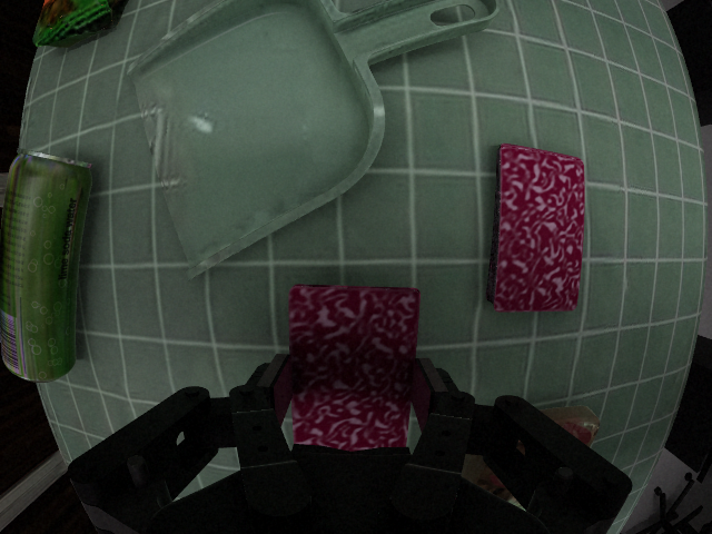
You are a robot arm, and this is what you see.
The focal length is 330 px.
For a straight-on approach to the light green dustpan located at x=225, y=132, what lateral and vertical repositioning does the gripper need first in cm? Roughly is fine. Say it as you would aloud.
seven centimetres left; twelve centimetres up
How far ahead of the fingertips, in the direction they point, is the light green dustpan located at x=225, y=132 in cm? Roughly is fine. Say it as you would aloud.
three centimetres
